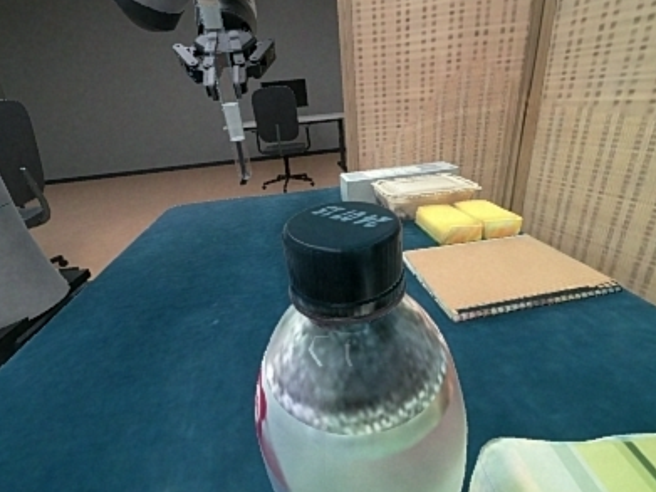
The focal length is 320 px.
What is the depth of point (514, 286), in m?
0.378
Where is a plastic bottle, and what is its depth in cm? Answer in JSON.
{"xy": [328, 412], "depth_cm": 7.3}
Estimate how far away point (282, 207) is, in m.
0.763
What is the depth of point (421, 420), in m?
0.074
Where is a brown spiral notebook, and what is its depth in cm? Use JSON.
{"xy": [462, 276], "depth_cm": 40.6}
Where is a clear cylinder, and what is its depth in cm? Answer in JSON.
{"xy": [235, 118], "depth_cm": 39.6}
